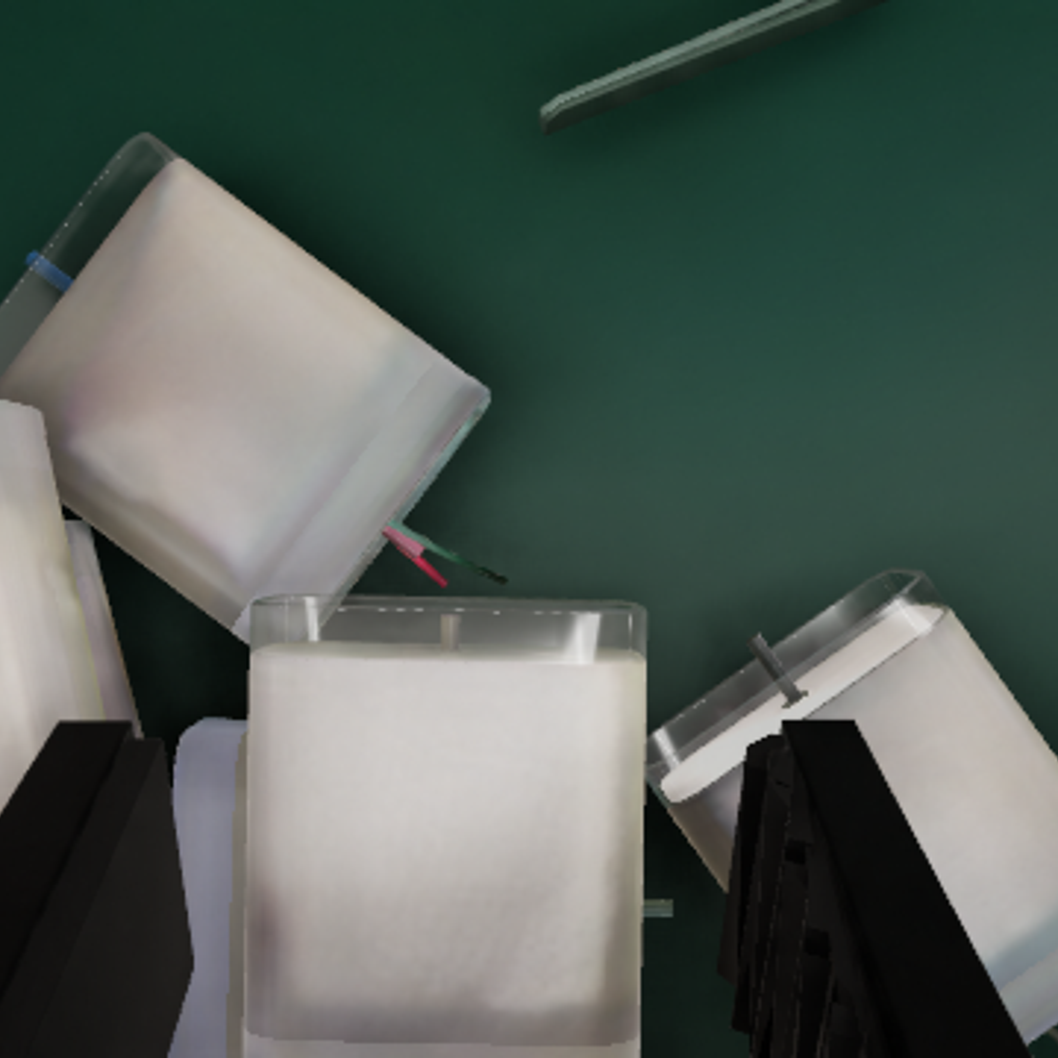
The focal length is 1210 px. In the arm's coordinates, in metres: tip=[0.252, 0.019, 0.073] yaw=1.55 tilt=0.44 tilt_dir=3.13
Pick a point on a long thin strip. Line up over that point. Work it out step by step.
Long thin strip: pixel (821, 13)
Spot straight below the gripper: (461, 831)
Error right in the picture ≈ 0.043 m
Error up in the picture ≈ 0.094 m
Picture right, in the arm's axes = (cos(yaw), sin(yaw)) = (cos(1.55), sin(1.55)) = (0.021, 1.000)
Picture up, in the arm's axes = (-sin(yaw), cos(yaw)) = (-1.000, 0.021)
Move = error right × picture right + error up × picture up = 0.043 × (0.021, 1.000) + 0.094 × (-1.000, 0.021) = (-0.093, 0.045) m
Target = tip + move = (0.252, 0.019) + (-0.093, 0.045) = (0.159, 0.064) m
Length of the move = √((-0.093)² + 0.045²) = 0.103 m
Lined up to begin with (within 0.02 m)? 0.103 ≥ 0.02, so no
